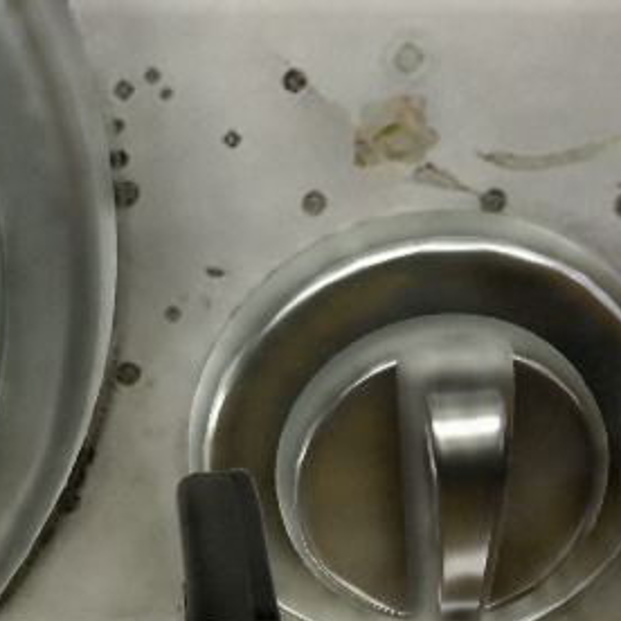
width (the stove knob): 35 mm.
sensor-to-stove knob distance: 166 mm.
